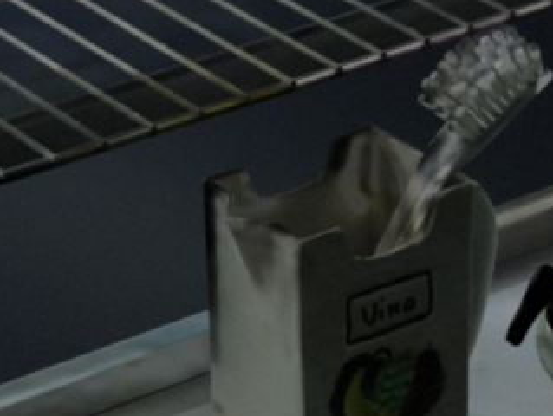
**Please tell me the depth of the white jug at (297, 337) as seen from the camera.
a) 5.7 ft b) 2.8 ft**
a

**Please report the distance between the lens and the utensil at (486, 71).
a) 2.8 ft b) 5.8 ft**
b

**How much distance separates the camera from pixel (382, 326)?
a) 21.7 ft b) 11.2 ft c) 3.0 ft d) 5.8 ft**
d

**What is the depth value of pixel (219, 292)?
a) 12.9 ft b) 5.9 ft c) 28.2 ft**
b

